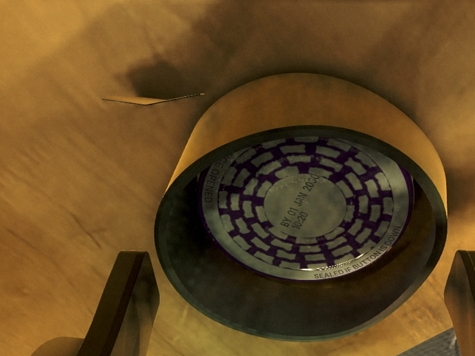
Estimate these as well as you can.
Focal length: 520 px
the tape roll, width
a) 7.9 centimetres b) 11.3 centimetres
Answer: a
Estimate the camera's range to the tape roll.
a) 30.1 centimetres b) 16.1 centimetres
Answer: b
